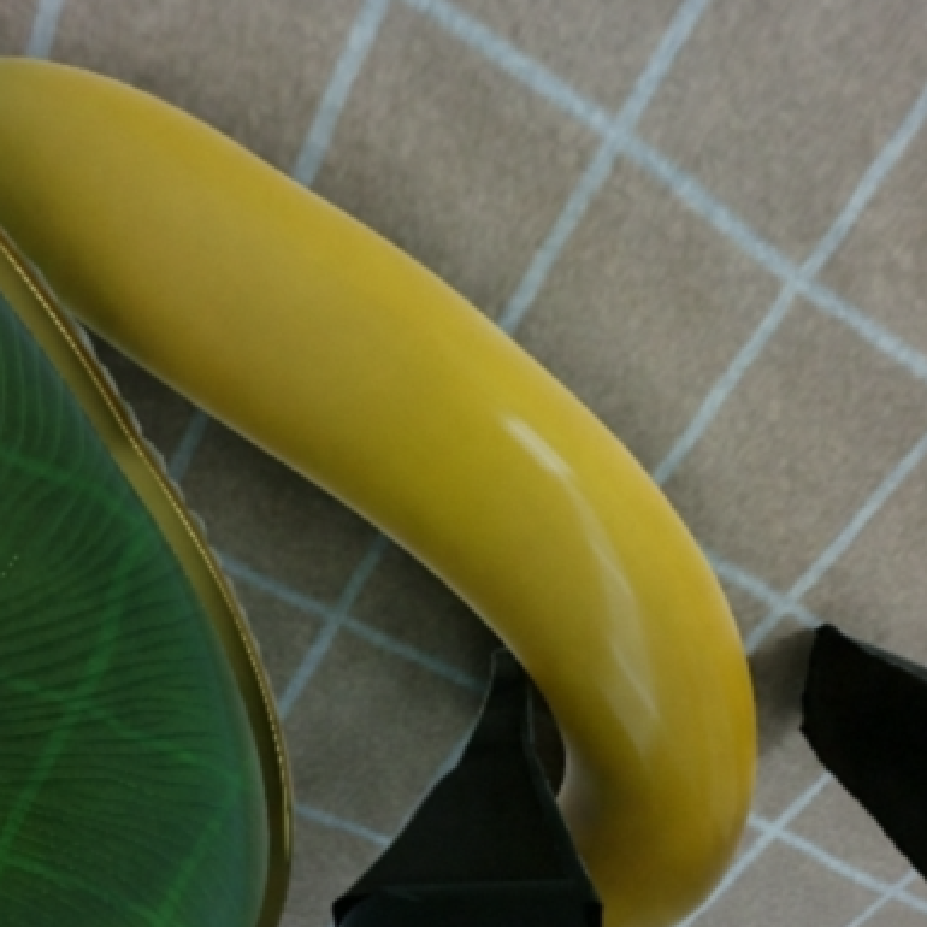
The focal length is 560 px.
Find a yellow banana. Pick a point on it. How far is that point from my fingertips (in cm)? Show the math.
Where the fingertips would meet: at (666, 680), depth ≈ 11.8 cm
Yellow banana: at (424, 367), depth ≈ 6.5 cm
Forward = object depth − fingertip depth = 6.5 − 11.8 = -5.3 cm
Right of the fingertips ≈ -4.8 cm
Down from the fingertips ≈ -5.0 cm
Total distance = √(forward² + right² + down²) = √((-5.3)² + (-4.8)² + (-5.0)²) = 8.7 cm
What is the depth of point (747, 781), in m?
0.09
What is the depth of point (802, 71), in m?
0.08
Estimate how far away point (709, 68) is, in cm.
8.3
